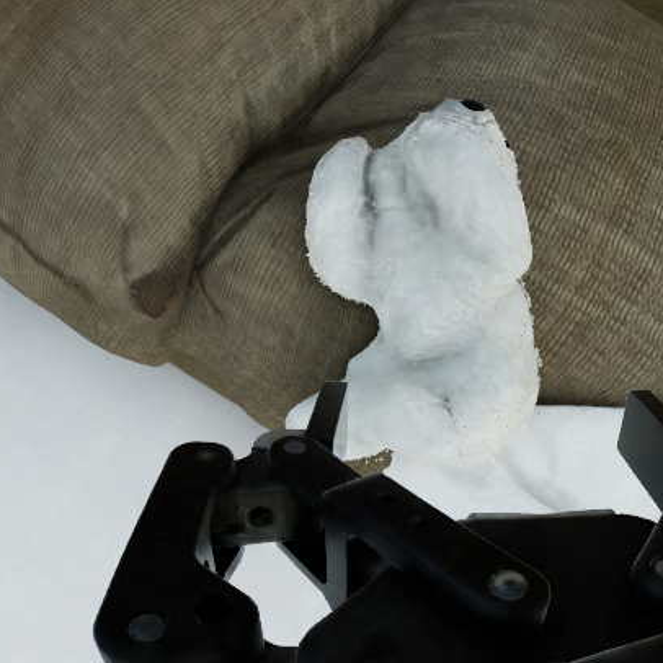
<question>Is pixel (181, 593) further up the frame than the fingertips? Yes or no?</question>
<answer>No</answer>
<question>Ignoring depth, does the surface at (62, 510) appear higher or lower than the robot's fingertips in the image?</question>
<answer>Lower</answer>
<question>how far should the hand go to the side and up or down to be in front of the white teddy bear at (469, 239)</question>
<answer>Left 0.0 in, then up 1.7 in</answer>
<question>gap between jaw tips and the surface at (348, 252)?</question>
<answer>Approx. 4.2 in</answer>
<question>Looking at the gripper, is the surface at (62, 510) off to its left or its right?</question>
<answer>Left</answer>
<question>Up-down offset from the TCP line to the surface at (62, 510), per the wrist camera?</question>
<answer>Down 7.2 in</answer>
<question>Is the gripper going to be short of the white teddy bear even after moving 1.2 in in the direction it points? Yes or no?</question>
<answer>Yes</answer>
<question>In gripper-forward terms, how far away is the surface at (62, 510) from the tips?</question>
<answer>Approx. 5.8 in</answer>
